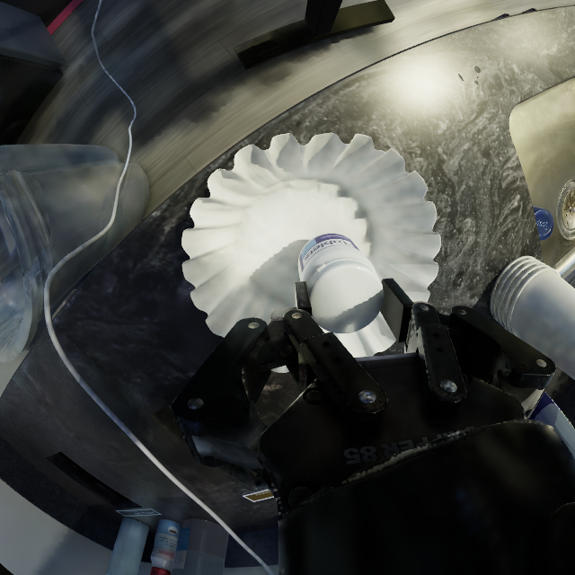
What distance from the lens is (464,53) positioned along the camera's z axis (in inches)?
6.57

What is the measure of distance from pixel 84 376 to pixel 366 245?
38.1 cm

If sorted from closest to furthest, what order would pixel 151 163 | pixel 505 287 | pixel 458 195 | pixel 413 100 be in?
pixel 413 100, pixel 458 195, pixel 505 287, pixel 151 163

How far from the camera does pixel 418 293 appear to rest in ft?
0.680

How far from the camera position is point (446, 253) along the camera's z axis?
24.8 centimetres

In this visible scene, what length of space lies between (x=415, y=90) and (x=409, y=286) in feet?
0.544

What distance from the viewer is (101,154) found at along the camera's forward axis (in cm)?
81.4

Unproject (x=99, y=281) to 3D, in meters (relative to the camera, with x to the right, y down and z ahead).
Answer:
(-0.193, -0.006, 0.255)

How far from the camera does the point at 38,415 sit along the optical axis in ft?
1.191

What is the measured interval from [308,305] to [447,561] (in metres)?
0.117

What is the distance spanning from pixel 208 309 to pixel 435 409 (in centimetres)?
16.1

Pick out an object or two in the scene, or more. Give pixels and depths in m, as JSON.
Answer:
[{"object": "white cable", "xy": [67, 365], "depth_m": 0.274}]

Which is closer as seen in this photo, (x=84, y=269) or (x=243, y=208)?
(x=243, y=208)

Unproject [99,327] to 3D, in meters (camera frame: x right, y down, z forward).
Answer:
(-0.212, 0.045, 0.278)

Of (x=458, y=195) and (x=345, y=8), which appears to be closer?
(x=458, y=195)

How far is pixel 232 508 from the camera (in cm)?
45.9

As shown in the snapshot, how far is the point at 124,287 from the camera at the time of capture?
25.9 centimetres

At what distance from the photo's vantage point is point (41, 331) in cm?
75.9
